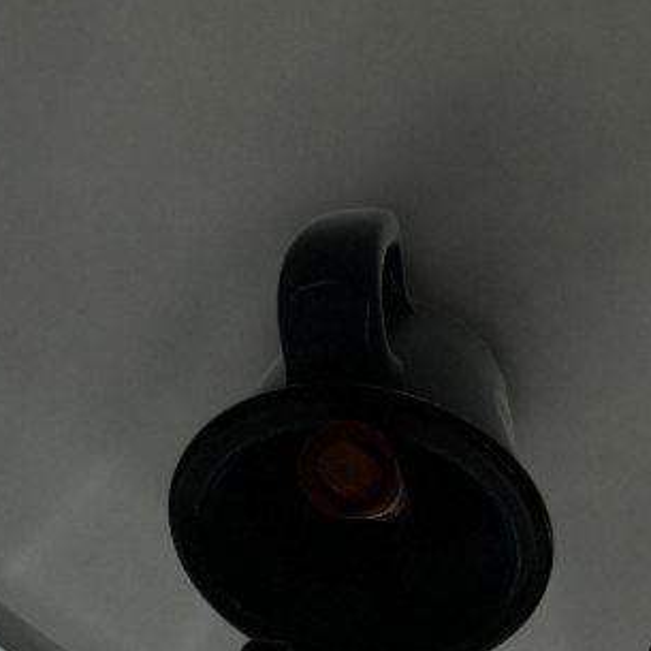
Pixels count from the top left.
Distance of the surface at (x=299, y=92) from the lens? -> Its depth is about 0.191 m.
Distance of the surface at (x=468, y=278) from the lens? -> Its depth is about 0.199 m.
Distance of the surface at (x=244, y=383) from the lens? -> Its depth is about 0.233 m.
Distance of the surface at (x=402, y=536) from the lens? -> Its depth is about 0.204 m.
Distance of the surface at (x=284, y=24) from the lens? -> Its depth is about 0.184 m.
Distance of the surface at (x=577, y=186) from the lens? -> Its depth is about 0.179 m.
